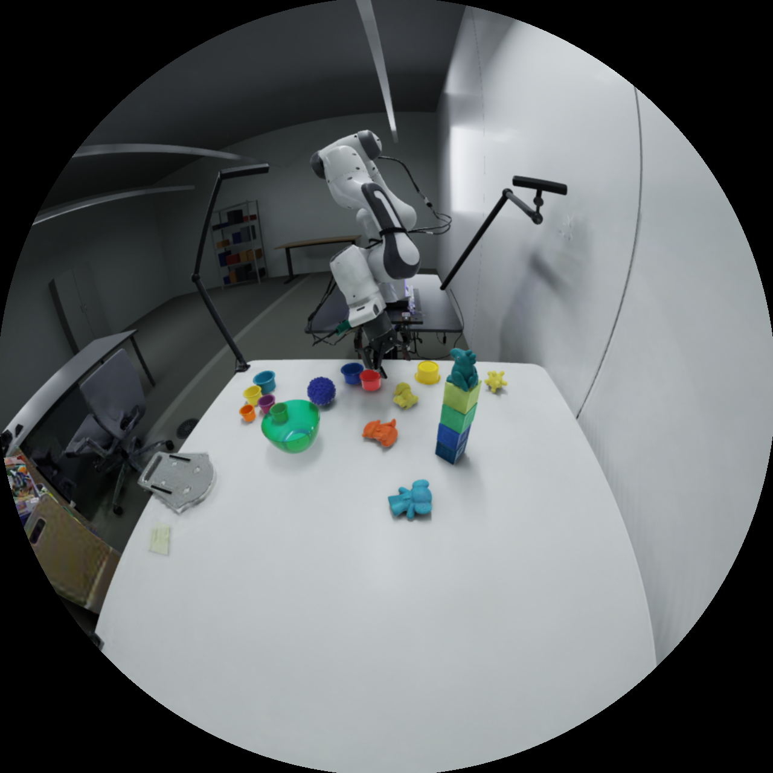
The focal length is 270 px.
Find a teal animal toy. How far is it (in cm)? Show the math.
Pixel: (463, 369)
Opposite edges: (461, 388), (466, 350)
Apparent size = √((466 - 461)² + (388 - 350)²) = 38 px
True size ≈ 6.9 cm
Depth = focal length × true size / apparent size = 270 × 6.9 / 38 = 49.0 cm
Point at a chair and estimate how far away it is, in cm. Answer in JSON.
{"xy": [110, 412], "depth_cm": 90.2}
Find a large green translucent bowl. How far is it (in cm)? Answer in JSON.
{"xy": [287, 430], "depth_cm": 68.9}
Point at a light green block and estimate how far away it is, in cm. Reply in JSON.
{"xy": [452, 393], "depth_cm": 50.5}
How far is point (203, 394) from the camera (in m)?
1.867
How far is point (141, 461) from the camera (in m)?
1.266
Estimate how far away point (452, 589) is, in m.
0.369
